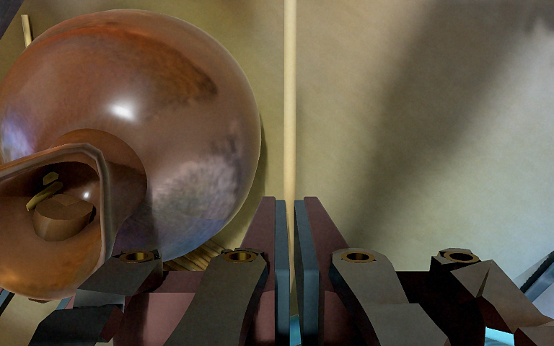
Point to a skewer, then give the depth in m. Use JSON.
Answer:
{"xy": [27, 29], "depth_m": 0.335}

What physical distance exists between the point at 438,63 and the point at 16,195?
0.845 ft

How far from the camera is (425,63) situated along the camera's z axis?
0.335 m

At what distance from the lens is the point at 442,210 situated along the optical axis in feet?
1.236

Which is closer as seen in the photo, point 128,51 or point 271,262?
point 271,262

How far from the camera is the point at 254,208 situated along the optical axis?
0.385 metres

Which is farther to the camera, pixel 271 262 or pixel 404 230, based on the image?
pixel 404 230

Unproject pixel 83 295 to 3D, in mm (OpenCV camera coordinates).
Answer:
(-29, 18, 77)

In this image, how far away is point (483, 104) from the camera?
1.127ft

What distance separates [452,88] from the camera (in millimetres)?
340

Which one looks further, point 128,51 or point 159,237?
point 159,237

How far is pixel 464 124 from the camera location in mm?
350

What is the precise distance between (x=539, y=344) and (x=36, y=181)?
20.4 cm

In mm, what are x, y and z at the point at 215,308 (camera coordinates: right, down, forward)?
(-9, 19, 71)

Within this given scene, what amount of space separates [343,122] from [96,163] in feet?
0.690

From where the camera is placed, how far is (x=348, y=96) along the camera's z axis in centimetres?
34.7

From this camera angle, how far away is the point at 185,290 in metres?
0.089

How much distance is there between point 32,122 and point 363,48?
7.98 inches
